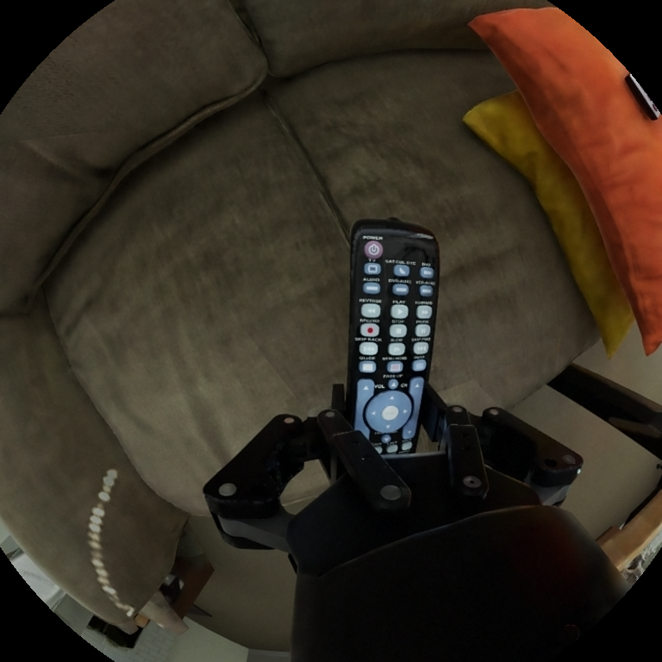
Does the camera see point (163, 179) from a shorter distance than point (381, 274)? nope
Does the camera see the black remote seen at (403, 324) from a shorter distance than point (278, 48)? yep
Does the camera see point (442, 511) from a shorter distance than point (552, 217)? yep
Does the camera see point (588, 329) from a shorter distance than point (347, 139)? nope
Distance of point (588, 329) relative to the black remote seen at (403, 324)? 457 millimeters
